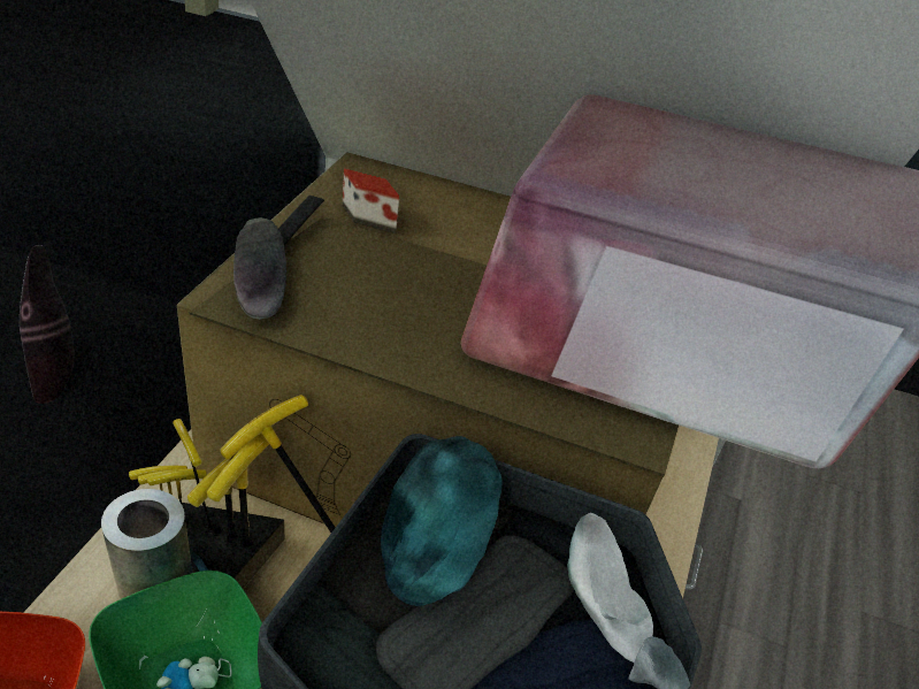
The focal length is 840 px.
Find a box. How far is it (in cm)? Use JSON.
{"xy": [657, 270], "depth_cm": 84.8}
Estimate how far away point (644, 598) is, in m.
0.883
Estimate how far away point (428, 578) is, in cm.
82.6
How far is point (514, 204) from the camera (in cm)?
87.0
